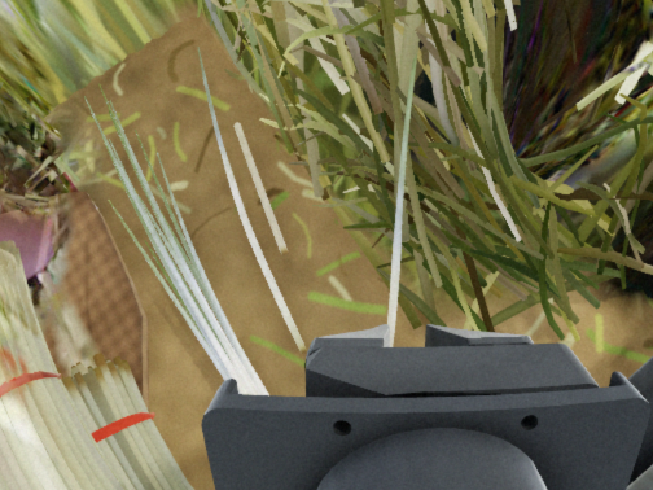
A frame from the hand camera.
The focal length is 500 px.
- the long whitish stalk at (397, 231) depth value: 23.0 cm
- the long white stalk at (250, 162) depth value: 32.9 cm
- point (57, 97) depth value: 36.0 cm
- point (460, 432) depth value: 9.5 cm
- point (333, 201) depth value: 30.6 cm
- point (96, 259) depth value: 30.6 cm
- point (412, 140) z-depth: 22.9 cm
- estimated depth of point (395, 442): 9.5 cm
